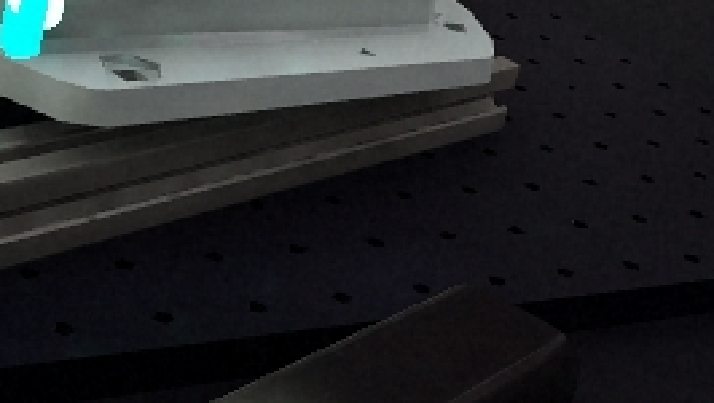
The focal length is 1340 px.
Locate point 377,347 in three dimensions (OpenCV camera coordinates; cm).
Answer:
(0.4, 3.2, 28.7)

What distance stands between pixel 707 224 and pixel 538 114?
0.086 metres

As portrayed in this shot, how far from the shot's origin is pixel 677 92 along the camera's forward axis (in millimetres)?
558

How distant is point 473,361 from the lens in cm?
29.0

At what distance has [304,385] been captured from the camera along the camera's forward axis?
0.269 meters

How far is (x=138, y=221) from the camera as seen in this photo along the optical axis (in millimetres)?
354

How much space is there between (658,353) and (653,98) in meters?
0.185

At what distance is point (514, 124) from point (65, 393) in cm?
23.2

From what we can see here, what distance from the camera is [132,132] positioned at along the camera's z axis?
1.195 feet

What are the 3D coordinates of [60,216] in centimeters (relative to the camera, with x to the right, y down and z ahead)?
(-7.6, 0.4, 34.0)

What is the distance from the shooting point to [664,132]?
1.678 feet

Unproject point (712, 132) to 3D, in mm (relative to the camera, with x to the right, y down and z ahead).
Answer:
(138, -26, 523)

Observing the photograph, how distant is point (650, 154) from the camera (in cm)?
48.8

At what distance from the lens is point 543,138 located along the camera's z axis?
1.576 feet

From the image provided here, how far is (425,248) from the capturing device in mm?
384
